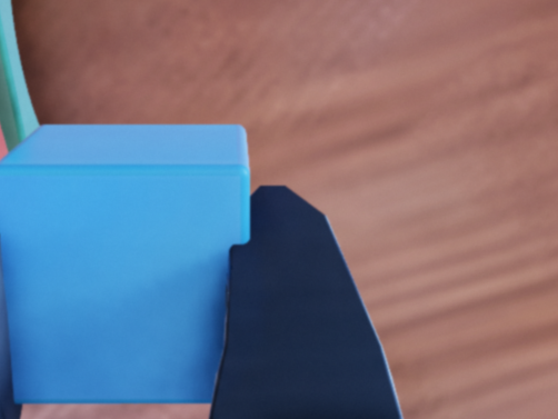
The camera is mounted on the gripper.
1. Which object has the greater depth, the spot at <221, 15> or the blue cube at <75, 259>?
The spot at <221, 15>.
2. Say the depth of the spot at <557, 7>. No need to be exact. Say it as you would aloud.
Twenty centimetres.
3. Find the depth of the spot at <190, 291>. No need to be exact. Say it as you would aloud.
Eleven centimetres.
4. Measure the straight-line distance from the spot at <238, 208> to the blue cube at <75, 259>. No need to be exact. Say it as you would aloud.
Two centimetres.
